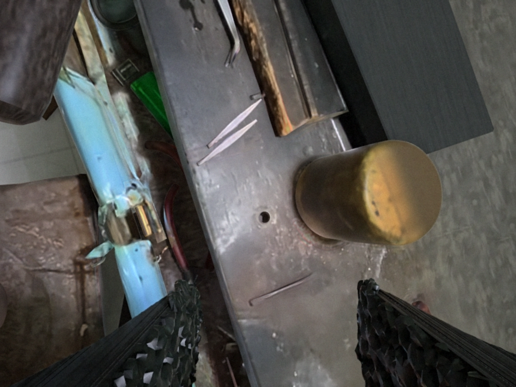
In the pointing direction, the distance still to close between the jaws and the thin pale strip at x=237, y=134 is 15.3 centimeters.
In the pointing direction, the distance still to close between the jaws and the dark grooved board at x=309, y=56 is 17.4 centimeters.
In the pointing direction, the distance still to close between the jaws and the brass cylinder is 9.1 centimeters.
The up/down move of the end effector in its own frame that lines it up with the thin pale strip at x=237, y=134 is 1.3 centimeters up.
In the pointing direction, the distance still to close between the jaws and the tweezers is 18.0 centimeters.
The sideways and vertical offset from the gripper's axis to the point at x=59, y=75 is 13.2 centimeters left and 4.9 centimeters up.
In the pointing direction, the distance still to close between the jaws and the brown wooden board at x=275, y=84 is 16.1 centimeters.
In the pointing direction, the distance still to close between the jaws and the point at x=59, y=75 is 16.0 centimeters.
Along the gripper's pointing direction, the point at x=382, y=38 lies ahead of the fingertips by 16.5 centimeters.
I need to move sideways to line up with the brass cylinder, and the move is 6.1 centimeters right.
